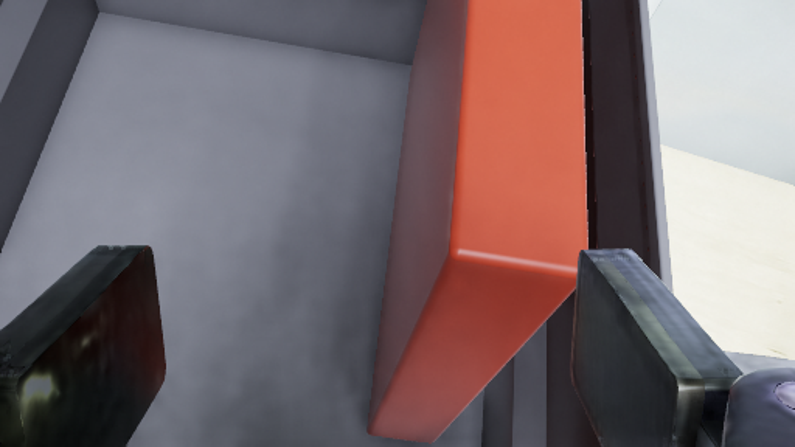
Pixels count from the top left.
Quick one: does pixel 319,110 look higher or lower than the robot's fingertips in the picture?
higher
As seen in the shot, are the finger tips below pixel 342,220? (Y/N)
Y
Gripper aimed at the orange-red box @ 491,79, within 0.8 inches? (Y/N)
N
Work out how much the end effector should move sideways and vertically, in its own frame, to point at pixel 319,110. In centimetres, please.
left 5.1 / down 3.9
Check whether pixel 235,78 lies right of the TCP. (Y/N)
N
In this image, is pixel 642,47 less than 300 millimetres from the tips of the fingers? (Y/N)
Y
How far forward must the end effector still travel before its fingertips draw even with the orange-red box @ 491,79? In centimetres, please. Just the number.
12.7
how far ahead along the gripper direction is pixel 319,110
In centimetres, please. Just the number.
40.8
